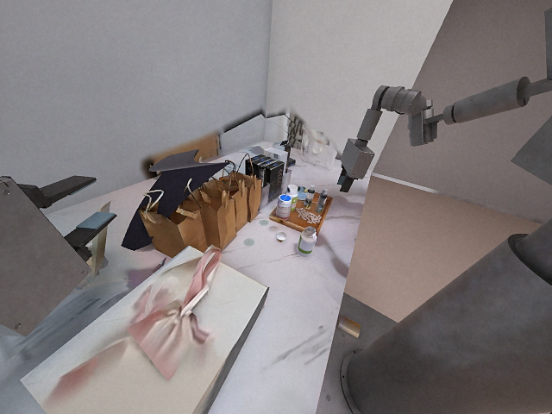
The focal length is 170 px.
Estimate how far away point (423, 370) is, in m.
0.31
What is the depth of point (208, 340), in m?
0.28
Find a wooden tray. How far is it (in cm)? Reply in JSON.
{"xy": [297, 222], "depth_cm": 66.1}
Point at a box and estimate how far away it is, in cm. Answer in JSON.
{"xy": [134, 363], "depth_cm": 24.6}
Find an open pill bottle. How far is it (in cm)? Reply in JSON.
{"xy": [308, 247], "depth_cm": 51.0}
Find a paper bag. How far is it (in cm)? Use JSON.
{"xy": [178, 238], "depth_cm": 43.2}
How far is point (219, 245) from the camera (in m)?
0.51
